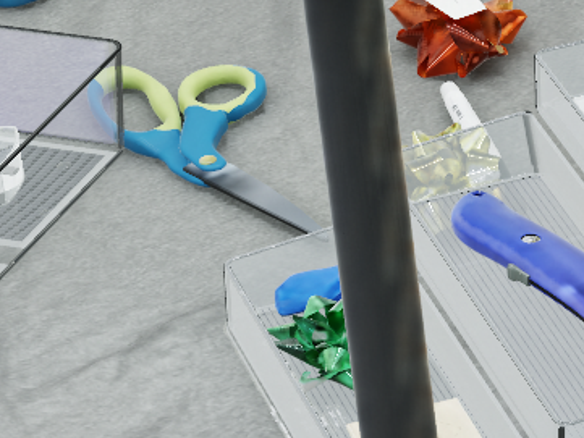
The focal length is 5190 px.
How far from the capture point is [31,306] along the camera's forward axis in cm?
236.8

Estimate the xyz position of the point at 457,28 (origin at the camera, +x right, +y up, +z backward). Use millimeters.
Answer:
(80, 92, -2507)

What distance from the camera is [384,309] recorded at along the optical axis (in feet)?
4.97

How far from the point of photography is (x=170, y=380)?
90.45 inches

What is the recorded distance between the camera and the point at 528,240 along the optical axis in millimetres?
2259

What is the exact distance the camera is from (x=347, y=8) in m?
1.47

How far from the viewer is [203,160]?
8.036 ft

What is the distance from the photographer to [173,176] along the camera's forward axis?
8.073 feet

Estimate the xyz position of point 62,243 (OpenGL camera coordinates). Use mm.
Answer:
(-107, -11, -2416)

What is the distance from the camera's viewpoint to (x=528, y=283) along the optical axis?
223.8 cm

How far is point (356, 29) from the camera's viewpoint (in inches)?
58.11

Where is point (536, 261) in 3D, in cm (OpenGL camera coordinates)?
(10.5, -1.8, -224.3)
